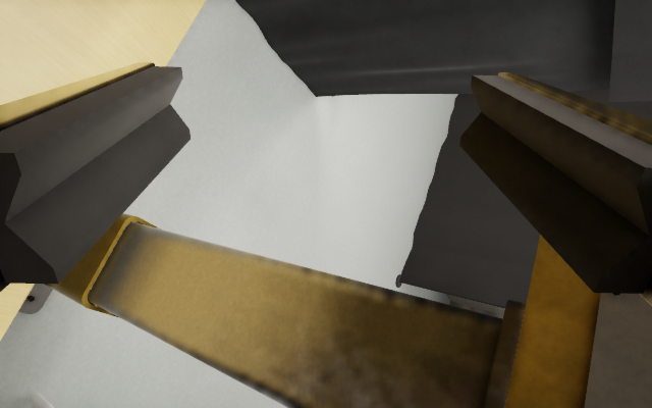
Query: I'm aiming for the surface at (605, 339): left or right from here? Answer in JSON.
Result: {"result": "right"}
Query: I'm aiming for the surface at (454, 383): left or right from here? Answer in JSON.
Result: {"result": "right"}
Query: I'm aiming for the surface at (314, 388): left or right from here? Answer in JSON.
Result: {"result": "left"}
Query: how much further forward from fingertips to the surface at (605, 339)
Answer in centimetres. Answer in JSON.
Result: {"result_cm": 8.4}
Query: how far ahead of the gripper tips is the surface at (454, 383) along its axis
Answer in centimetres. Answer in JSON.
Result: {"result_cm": 10.4}
